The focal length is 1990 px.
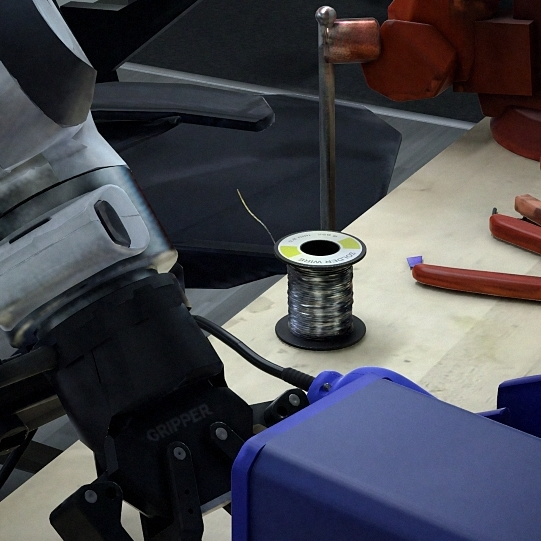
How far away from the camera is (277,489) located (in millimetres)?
783

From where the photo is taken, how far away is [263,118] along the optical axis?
214.1cm

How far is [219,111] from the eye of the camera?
84.88 inches

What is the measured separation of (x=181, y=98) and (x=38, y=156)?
1333 mm

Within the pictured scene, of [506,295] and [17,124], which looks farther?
[506,295]

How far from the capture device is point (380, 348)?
1181 mm

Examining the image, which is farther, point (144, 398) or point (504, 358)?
point (504, 358)

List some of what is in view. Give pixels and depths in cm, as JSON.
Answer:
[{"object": "red handled pliers", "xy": [507, 288], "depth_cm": 123.6}, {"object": "solder wire spool", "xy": [327, 279], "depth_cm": 116.6}]

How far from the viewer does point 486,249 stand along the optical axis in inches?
51.64

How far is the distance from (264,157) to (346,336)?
142.4cm

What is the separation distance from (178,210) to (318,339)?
126.8 centimetres

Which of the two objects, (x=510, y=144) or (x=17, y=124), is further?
(x=510, y=144)

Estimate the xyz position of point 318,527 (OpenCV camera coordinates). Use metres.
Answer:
(0.019, 0.100, 0.775)

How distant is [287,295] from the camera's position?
4.092 ft

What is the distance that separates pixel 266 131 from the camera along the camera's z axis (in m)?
2.688

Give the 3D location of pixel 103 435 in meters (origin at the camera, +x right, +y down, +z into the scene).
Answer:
(-0.073, 0.073, 0.873)

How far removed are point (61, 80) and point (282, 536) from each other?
0.207 meters

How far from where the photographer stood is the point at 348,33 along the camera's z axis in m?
1.462
